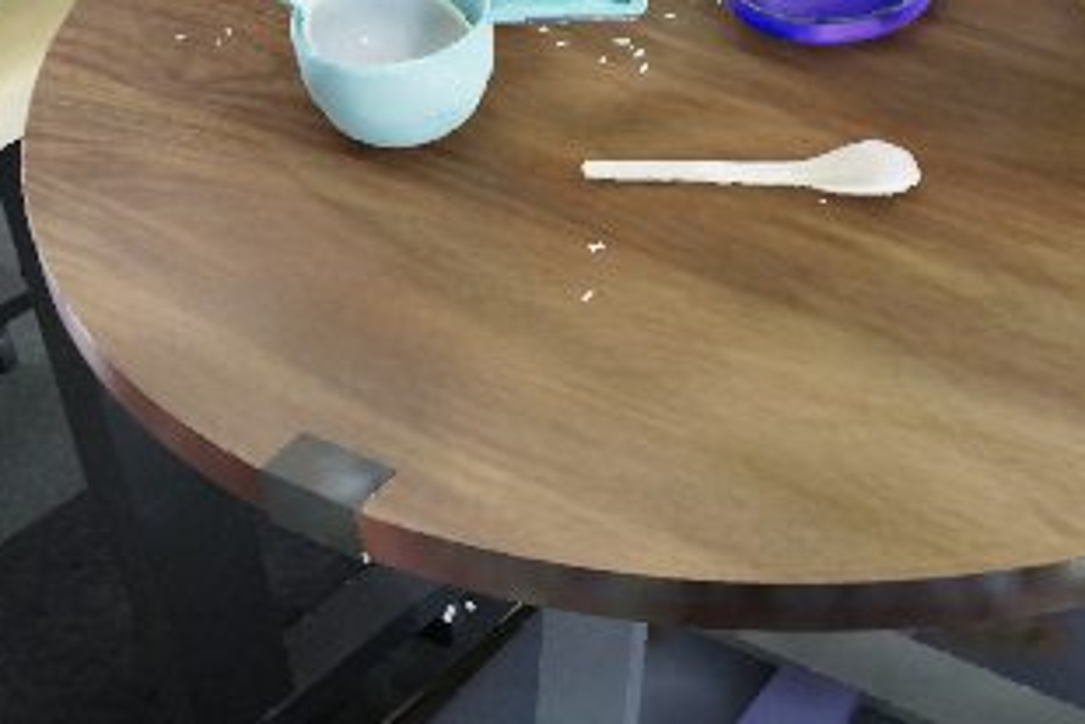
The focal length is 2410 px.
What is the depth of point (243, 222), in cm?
107.5
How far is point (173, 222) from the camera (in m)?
1.081
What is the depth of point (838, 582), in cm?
86.4
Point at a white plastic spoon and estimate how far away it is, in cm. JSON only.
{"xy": [838, 169], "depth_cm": 105.5}
